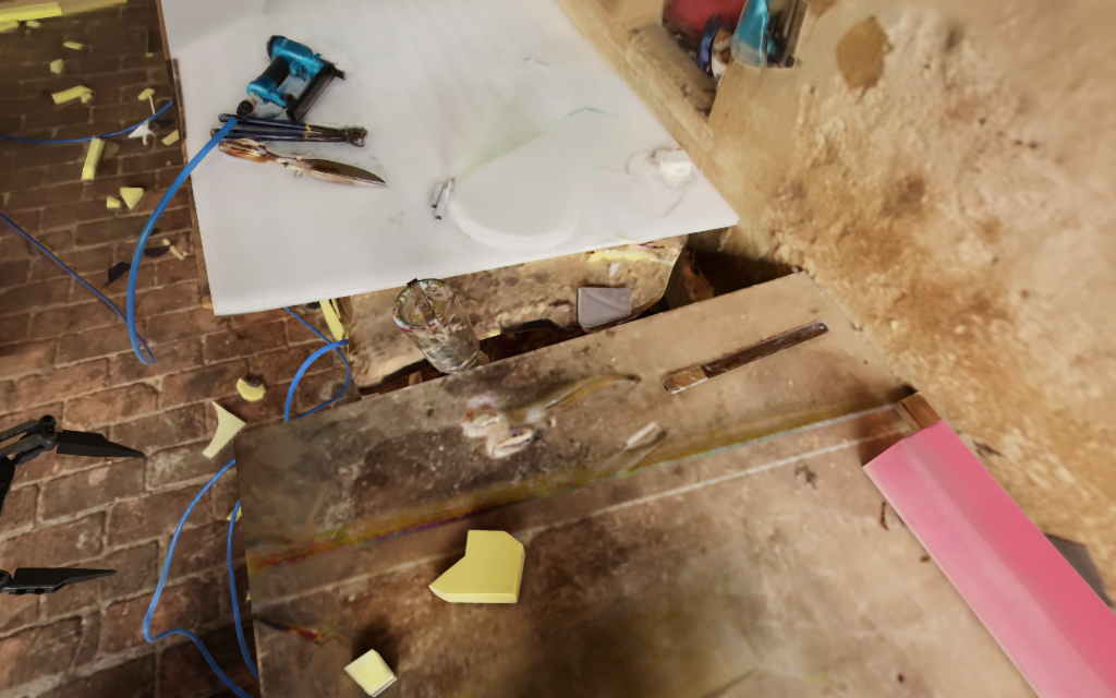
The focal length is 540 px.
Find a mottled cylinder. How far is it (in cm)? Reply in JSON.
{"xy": [419, 303], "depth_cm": 65.5}
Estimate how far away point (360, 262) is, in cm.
80.5
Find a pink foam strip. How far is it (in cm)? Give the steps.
Position in the image: (986, 554)
Edges: (964, 600), (1046, 537)
Apparent span = sqrt((1046 - 964)^2 + (600 - 537)^2) = 103 px
True span ≈ 11.3 cm
Distance = focal length * true span / apparent span = 540 * 11.3 / 103 = 59.2 cm
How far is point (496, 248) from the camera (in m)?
0.87
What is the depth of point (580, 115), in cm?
113.9
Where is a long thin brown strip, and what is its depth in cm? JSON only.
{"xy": [690, 381], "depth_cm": 76.9}
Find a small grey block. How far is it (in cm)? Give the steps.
Position in the image: (592, 313)
Edges: (576, 307), (631, 307)
Apparent span = 631 - 576 = 55 px
True span ≈ 8.7 cm
Distance = focal length * true span / apparent span = 540 * 8.7 / 55 = 85.4 cm
